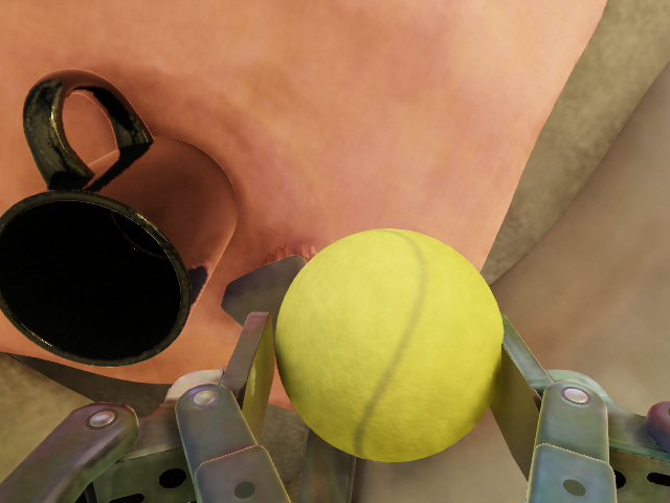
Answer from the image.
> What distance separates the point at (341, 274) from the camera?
11.8 centimetres
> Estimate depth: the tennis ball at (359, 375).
10.8 centimetres
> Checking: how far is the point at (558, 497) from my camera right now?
6.9 centimetres
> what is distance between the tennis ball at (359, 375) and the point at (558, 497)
4.8 centimetres
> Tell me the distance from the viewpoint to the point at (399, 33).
22.9 centimetres
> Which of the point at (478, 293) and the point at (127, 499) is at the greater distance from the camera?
The point at (478, 293)
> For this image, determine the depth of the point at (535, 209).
38.0 centimetres
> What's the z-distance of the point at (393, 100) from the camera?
24.3 centimetres
